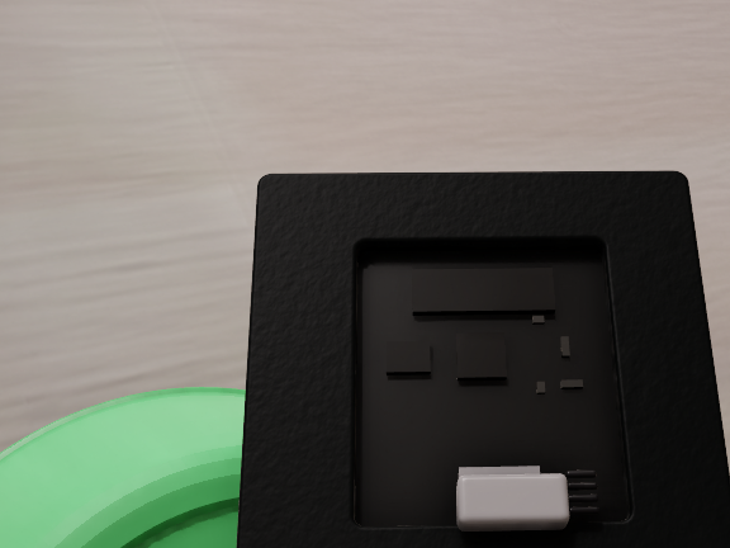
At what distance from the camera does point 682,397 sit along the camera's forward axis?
11.3cm

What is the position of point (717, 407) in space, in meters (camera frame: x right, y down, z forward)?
(0.035, 0.013, 0.112)

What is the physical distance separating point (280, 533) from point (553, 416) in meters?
0.029

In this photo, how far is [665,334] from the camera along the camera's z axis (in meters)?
0.116

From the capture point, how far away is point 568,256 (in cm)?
12.3

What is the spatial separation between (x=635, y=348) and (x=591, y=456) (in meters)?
0.012

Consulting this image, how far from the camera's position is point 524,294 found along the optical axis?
0.394 ft

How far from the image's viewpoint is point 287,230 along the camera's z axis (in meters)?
0.124

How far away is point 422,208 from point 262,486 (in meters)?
0.035

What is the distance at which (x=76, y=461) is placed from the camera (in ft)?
0.580

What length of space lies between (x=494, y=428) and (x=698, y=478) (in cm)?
2.1

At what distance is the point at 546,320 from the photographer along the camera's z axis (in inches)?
4.71

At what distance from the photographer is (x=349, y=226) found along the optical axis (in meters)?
0.123

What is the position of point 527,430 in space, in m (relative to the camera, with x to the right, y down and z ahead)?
(0.016, 0.016, 0.114)

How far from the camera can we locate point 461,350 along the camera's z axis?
0.385ft

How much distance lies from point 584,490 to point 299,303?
35 millimetres

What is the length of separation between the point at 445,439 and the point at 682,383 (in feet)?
0.081

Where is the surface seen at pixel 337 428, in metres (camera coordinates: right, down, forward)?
(-0.003, 0.015, 0.113)
